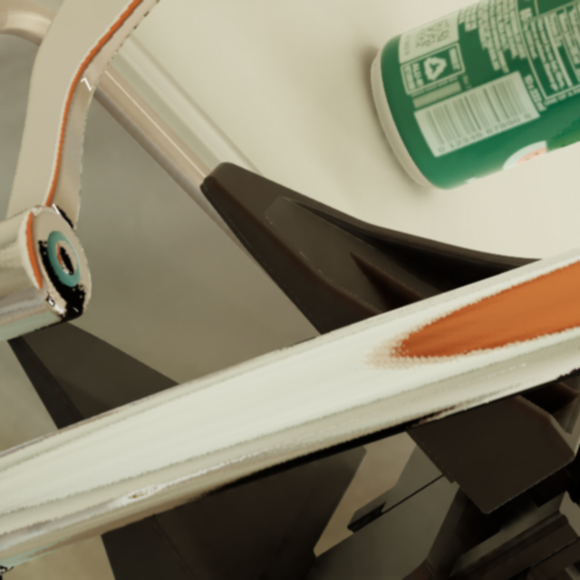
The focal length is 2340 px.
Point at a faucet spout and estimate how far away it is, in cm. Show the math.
Position in the image: (374, 378)
Edge pixels: (345, 326), (384, 438)
Size in the image = sqrt((384 - 345)^2 + (438 - 326)^2) = 119 px
True size: about 1.7 cm
Depth = focal length * true size / size in the image = 2340 * 1.7 / 119 = 33.4 cm
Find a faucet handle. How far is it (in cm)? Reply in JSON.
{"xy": [14, 259], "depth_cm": 38.9}
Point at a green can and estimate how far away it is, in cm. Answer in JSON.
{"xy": [561, 89], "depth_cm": 76.7}
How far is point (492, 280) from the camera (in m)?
0.328
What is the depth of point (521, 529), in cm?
42.6
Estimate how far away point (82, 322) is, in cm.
67.8
